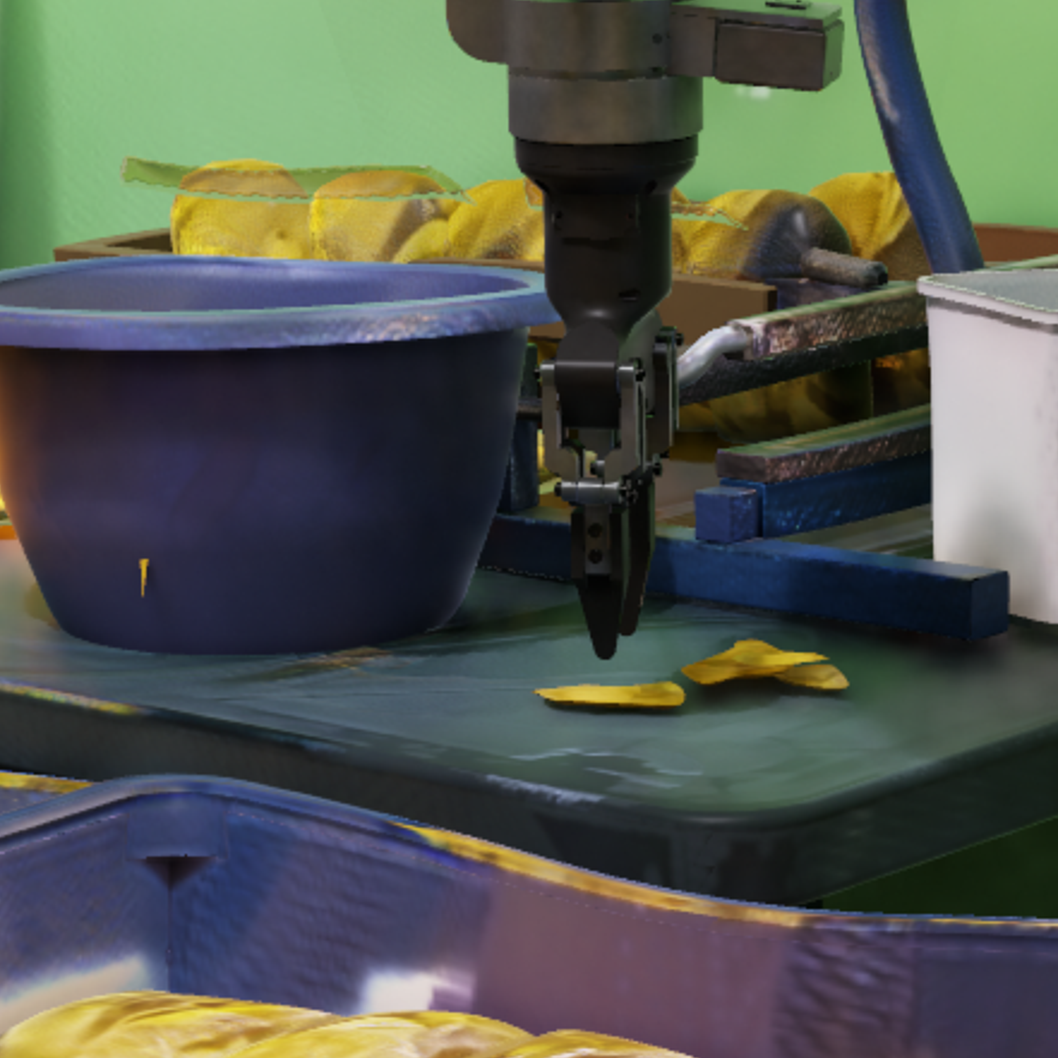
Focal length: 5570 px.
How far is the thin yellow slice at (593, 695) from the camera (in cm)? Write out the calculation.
Physical size ~ 5.4 cm
Endpoints: (545, 695), (683, 695)
Size in pixels = 683 - 545 = 138 px
Depth = focal length * physical size / size in pixels = 5570 * 5.4 / 138 = 218.0 cm
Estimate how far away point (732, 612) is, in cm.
233.8
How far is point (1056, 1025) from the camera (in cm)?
179.1
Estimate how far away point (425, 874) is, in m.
1.900
